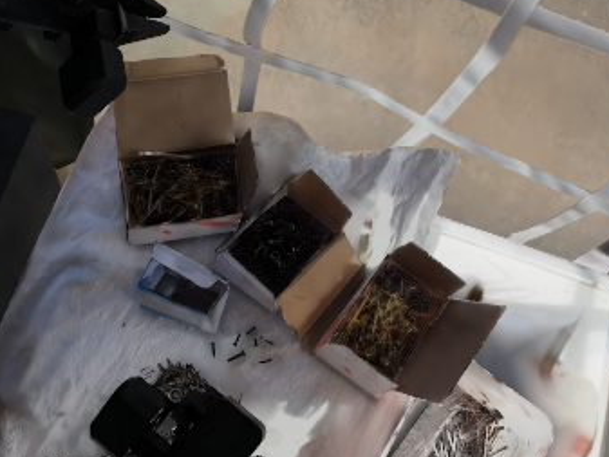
The spot at pixel (x=255, y=177) is at a depth of 85 cm.
From the viewpoint of this photo, the small white-blue box near (x=183, y=297) is 90 cm away.
The silver nails near (x=458, y=434) sits 89 cm from the camera.
